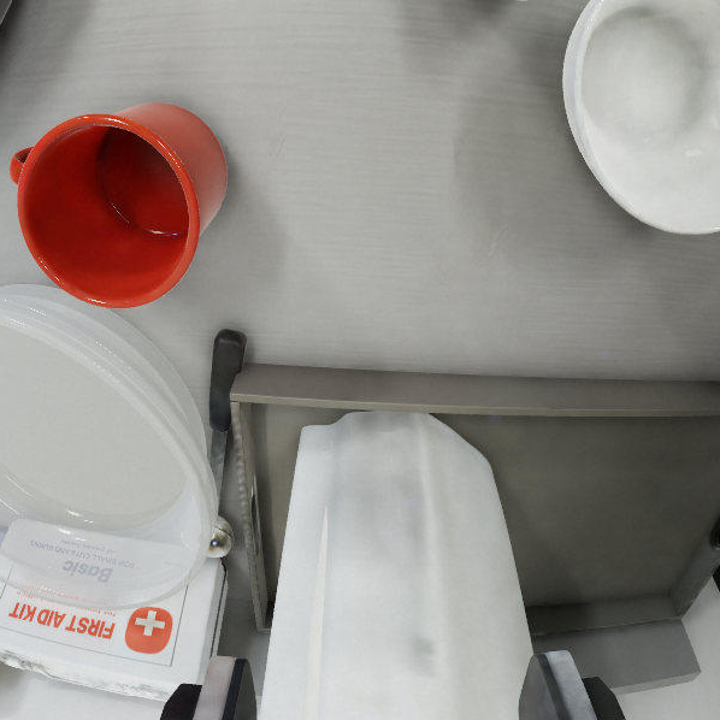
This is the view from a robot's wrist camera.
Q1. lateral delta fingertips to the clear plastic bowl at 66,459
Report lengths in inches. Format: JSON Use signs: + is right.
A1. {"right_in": -8.8}

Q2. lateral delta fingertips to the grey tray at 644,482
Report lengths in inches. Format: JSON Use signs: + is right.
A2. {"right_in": 8.5}

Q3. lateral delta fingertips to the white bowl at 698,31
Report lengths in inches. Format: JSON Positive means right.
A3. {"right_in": 6.9}

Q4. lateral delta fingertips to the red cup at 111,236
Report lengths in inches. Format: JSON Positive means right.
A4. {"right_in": -5.7}

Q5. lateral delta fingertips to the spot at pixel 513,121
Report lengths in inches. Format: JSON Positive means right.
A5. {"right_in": 3.0}

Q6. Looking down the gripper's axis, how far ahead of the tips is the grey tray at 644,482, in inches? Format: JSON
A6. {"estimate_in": 11.2}

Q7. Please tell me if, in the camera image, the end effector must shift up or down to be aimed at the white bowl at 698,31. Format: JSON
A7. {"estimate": "up"}

